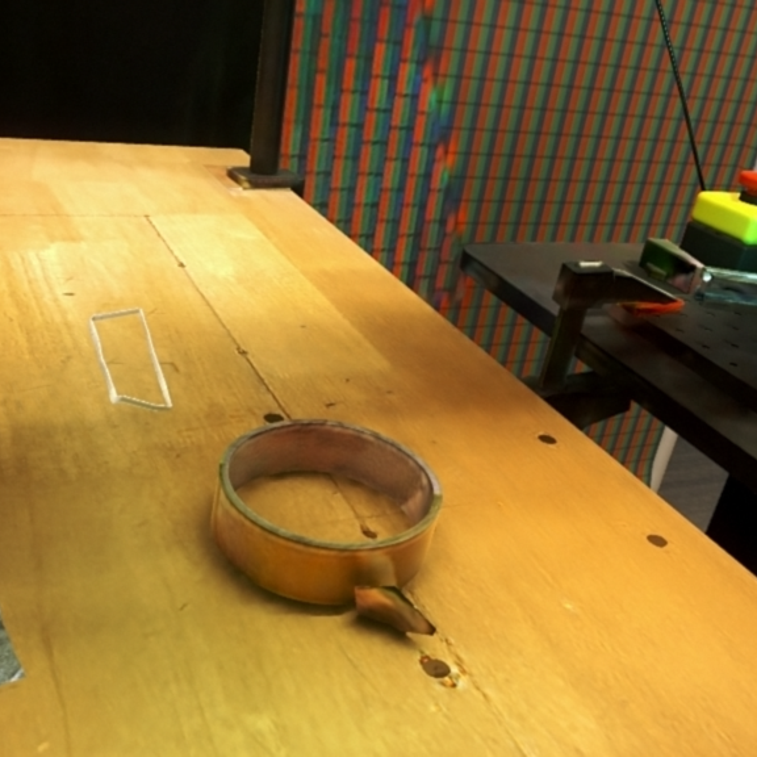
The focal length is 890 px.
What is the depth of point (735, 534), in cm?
101.5
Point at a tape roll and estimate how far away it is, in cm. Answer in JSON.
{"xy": [320, 561], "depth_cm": 28.9}
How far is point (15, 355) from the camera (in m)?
0.427
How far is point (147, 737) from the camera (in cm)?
24.1
